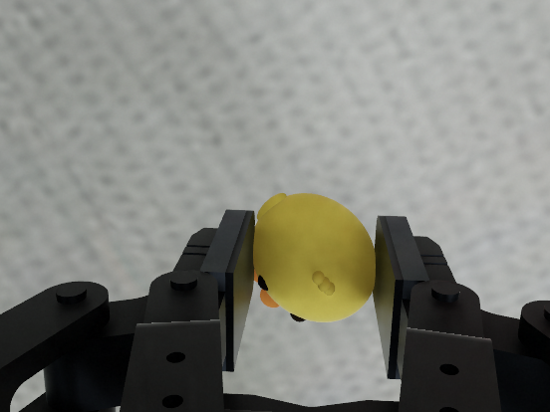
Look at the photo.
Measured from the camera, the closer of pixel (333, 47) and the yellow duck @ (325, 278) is the yellow duck @ (325, 278).
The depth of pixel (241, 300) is 5.4 inches.
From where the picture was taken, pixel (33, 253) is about 10.5 inches away.
